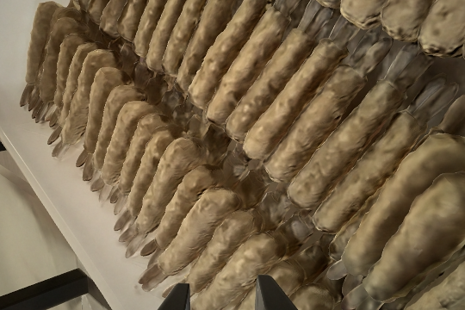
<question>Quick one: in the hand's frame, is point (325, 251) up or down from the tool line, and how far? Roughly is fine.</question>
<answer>7 cm down.</answer>
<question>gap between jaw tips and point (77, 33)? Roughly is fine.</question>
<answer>29 cm.</answer>
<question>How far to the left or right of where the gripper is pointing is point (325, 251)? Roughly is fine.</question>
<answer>5 cm to the right.</answer>
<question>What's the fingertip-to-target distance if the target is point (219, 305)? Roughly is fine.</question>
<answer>16 cm.</answer>
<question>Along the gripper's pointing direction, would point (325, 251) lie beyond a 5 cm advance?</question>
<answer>Yes.</answer>
